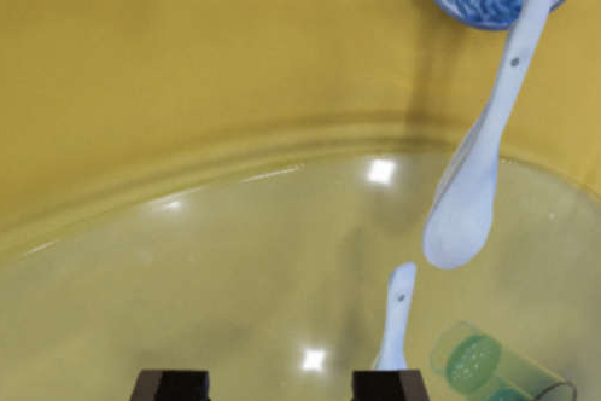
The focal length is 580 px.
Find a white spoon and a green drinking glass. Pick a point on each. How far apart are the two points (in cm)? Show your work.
White spoon: at (457, 215), depth ~ 30.6 cm
Green drinking glass: at (478, 376), depth ~ 33.6 cm
Gap across the image ~ 9.4 cm
Depth gap = 33.6 - 30.6 = 3.0 cm
Distance = sqrt(gap across the image**2 + depth gap**2) = sqrt(9.4**2 + 3.0**2) = 9.9 cm
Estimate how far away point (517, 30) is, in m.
0.24
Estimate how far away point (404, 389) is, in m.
0.12
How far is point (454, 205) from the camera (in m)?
0.30
